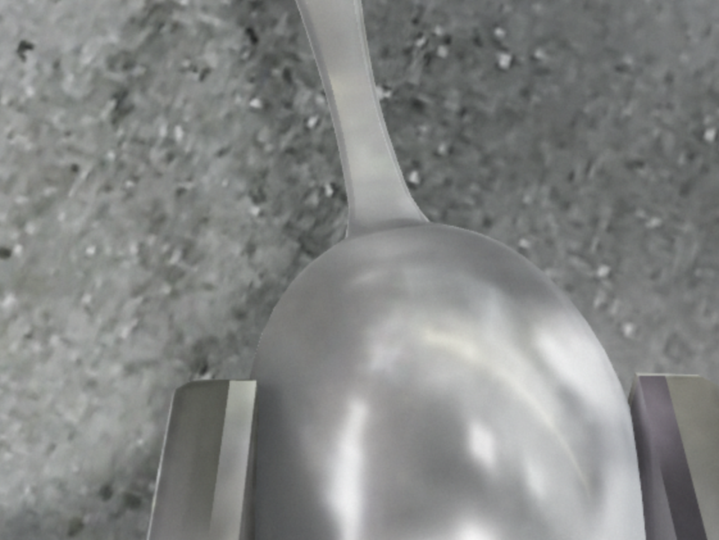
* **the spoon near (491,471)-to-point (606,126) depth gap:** 13.2 centimetres
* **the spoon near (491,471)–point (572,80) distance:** 14.9 centimetres
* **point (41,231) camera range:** 21.5 centimetres
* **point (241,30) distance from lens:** 22.0 centimetres
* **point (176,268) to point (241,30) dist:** 5.2 centimetres
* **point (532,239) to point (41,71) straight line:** 10.7 centimetres
